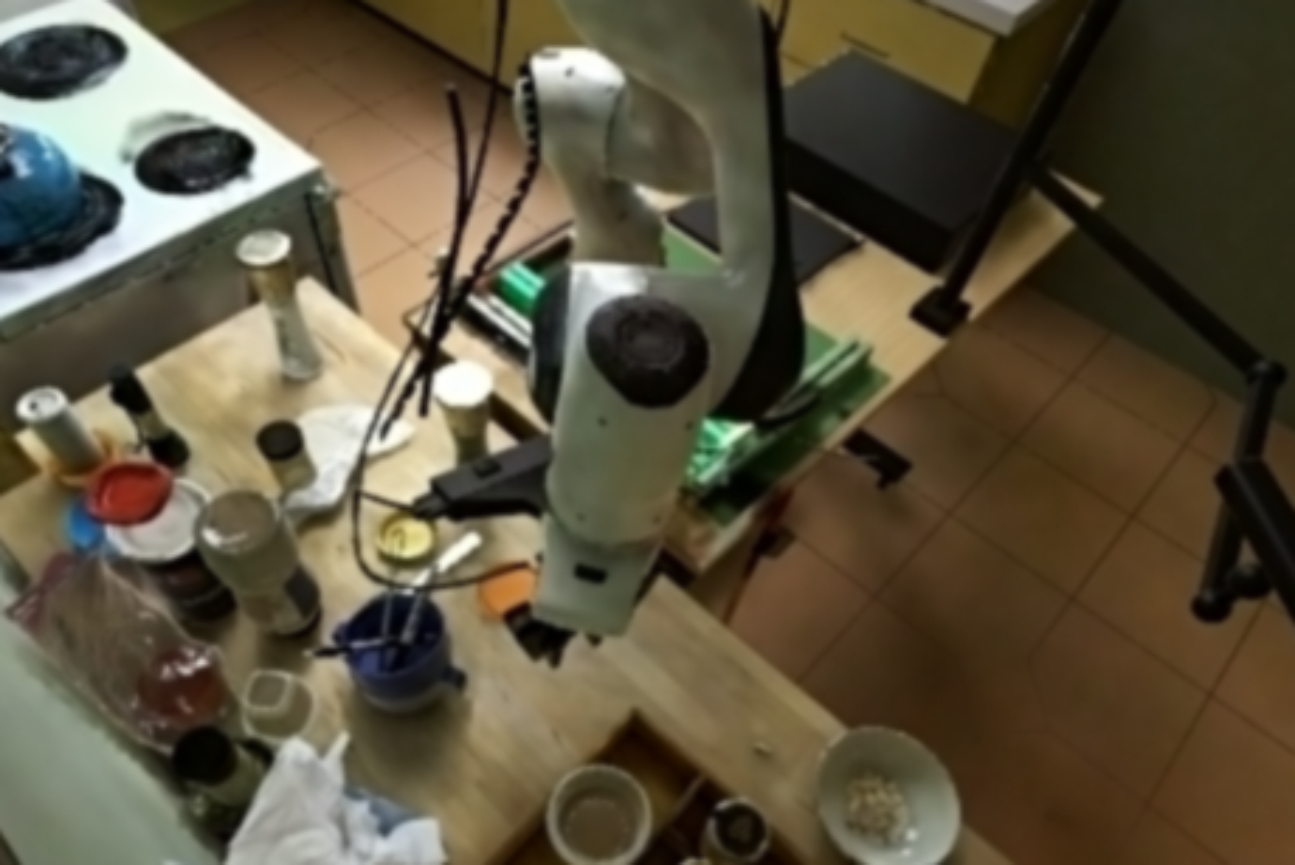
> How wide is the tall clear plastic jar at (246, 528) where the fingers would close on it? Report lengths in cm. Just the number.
8
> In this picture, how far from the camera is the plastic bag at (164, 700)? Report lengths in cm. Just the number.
76
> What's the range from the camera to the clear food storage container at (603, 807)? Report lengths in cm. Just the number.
80
